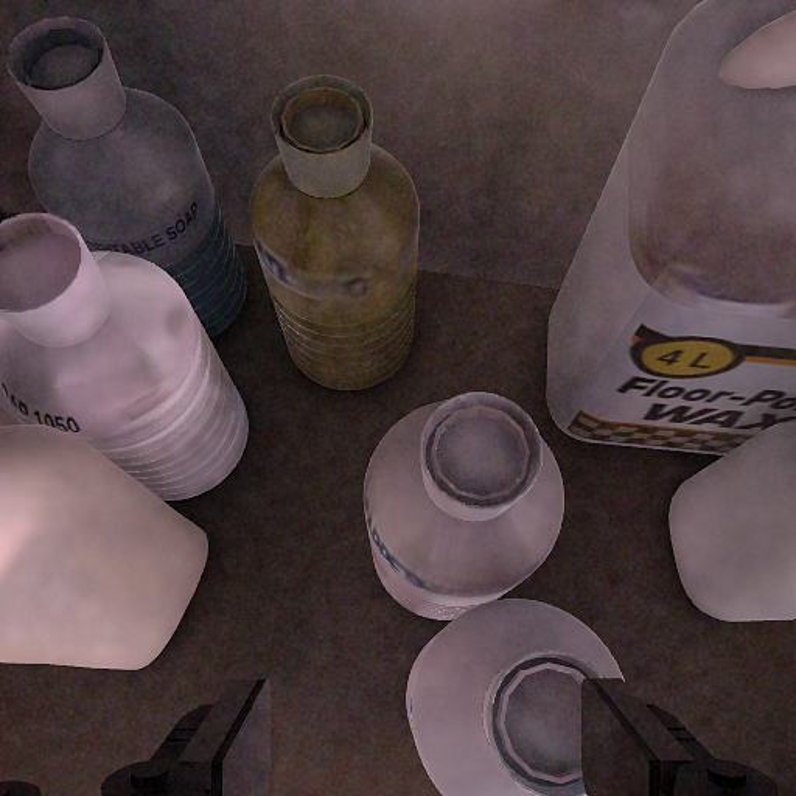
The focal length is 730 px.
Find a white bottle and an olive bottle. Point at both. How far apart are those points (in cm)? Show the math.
White bottle: pixel (70, 310), depth ≈ 28.0 cm
Olive bottle: pixel (364, 246), depth ≈ 34.2 cm
Gap across the image ≈ 11.6 cm
Depth gap = 34.2 − 28.0 = 6.2 cm
Distance = √(gap across the image² + depth gap²) = √(11.6² + 6.2²) = 13.2 cm
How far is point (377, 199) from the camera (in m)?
0.338
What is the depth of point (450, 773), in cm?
26.4
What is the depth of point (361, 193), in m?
0.332
